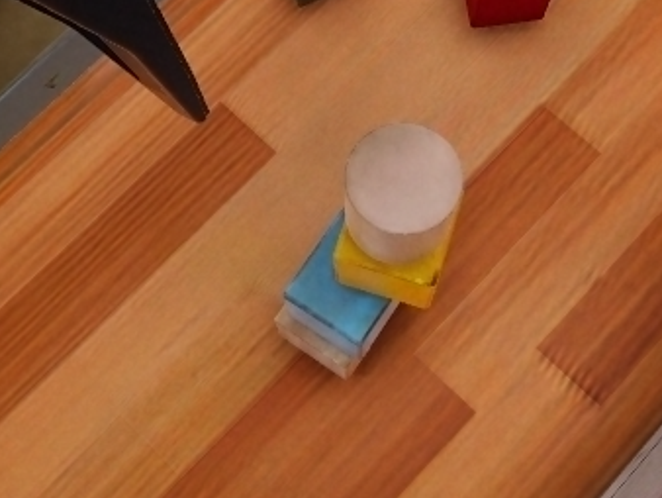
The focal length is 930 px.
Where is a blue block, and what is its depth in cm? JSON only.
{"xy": [341, 320], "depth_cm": 27.9}
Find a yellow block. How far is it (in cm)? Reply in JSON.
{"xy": [398, 287], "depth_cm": 26.2}
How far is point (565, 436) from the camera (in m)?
0.326
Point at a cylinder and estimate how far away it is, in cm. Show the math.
Location: (406, 161)
Endpoints: (345, 193), (462, 193)
Apparent size = 462 − 345 = 117 px
Actual size ≈ 2.8 cm
Depth = focal length × actual size / apparent size = 930 × 2.8 / 117 = 22.3 cm
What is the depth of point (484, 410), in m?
0.329
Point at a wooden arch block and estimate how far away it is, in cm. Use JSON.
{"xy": [308, 338], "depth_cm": 30.7}
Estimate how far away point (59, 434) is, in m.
0.331
